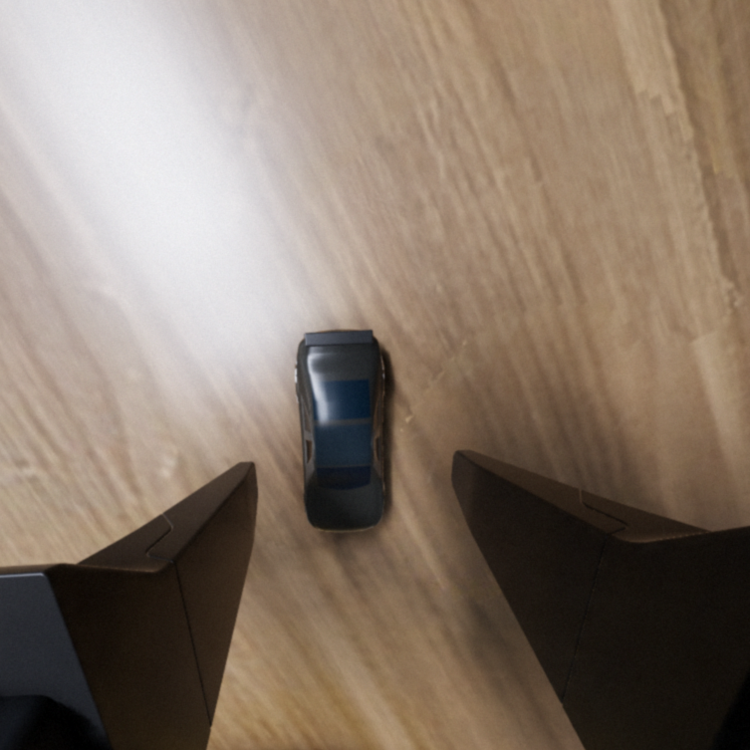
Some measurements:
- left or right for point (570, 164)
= right
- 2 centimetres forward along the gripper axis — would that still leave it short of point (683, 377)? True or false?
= True
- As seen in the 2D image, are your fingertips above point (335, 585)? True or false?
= True
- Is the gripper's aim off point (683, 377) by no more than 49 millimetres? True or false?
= False
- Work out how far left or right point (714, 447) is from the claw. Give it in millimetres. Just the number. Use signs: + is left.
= -137
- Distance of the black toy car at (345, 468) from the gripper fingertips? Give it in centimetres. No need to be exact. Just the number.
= 2
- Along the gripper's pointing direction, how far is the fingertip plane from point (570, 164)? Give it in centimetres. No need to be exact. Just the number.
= 5
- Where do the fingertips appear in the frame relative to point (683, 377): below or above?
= Below
